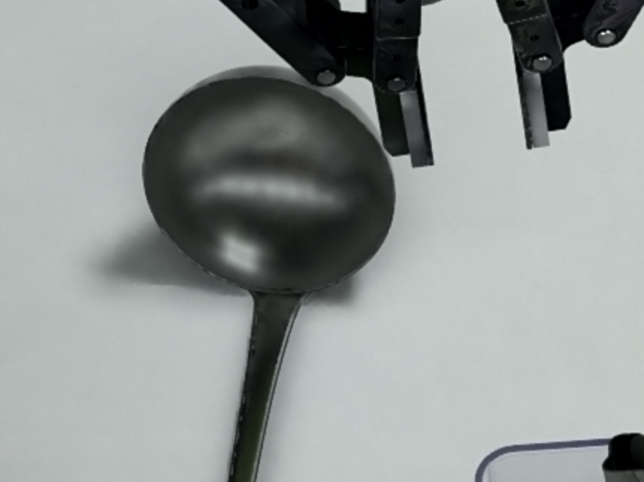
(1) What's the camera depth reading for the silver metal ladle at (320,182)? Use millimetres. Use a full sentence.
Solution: The distance from the camera to the silver metal ladle at (320,182) is 1178 mm.
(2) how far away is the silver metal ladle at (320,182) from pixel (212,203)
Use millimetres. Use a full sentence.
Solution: The silver metal ladle at (320,182) lies at a distance from pixel (212,203) of about 39 mm.
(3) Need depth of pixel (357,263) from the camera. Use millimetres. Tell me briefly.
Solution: The distance between the lens and pixel (357,263) is 1161 mm.
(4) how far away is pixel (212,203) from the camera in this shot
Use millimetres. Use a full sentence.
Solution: Relative to the camera, pixel (212,203) sits at a depth of 1180 mm.
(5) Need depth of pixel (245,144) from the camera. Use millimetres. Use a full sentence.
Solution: As far as I can tell, pixel (245,144) is 1177 mm from the camera.
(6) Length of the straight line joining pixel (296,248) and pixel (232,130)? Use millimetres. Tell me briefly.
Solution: The straight-line distance between pixel (296,248) and pixel (232,130) is 49 mm.
